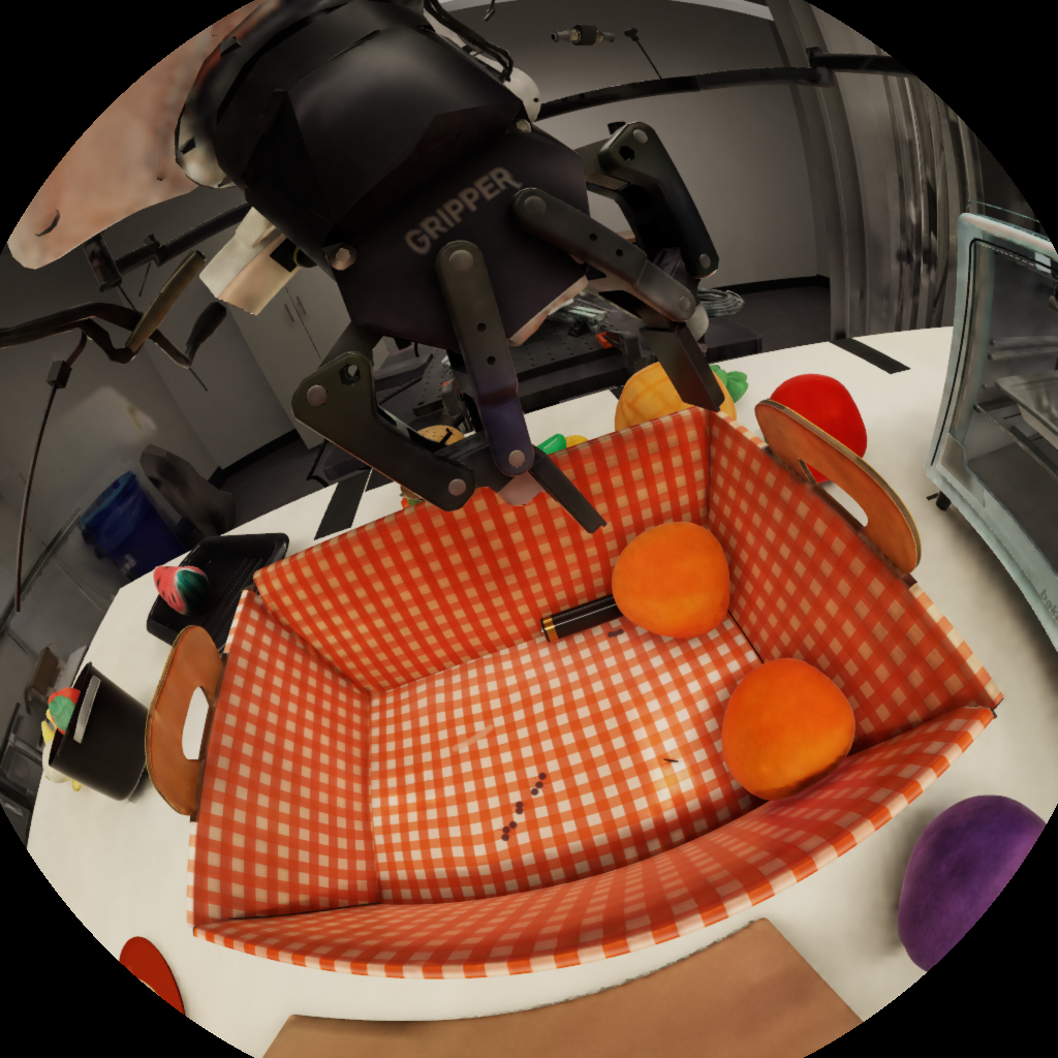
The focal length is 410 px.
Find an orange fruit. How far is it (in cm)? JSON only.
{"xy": [668, 560], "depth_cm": 16.9}
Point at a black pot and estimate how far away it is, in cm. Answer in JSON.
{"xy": [105, 715], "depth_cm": 18.3}
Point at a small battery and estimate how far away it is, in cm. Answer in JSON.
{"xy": [553, 623], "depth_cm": 20.9}
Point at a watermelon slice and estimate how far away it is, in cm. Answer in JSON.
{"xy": [192, 589], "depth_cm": 31.7}
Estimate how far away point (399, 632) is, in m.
0.207
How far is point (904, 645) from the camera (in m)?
0.085
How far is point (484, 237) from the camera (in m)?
0.088
